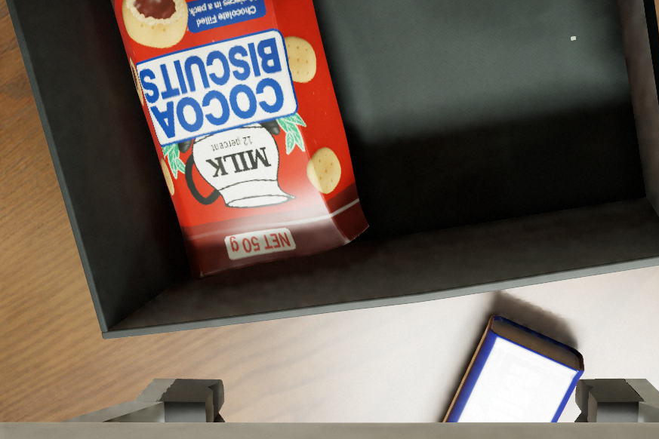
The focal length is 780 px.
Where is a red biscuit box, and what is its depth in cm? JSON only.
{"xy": [297, 193], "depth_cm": 27.8}
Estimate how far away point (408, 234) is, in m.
0.318
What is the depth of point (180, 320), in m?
0.264
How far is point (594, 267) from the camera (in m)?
0.230
